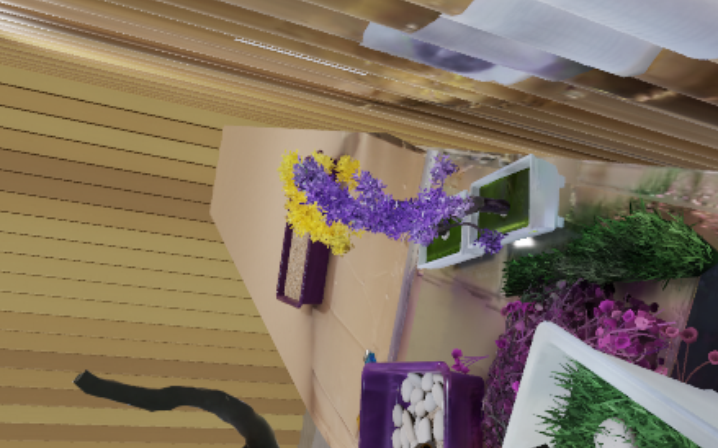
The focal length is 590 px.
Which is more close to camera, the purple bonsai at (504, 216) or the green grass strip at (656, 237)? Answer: green grass strip
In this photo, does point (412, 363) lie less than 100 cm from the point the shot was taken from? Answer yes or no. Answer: Yes
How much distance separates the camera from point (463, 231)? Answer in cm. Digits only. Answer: 59.4
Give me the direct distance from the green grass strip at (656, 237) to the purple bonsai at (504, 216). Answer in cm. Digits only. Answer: 16.6
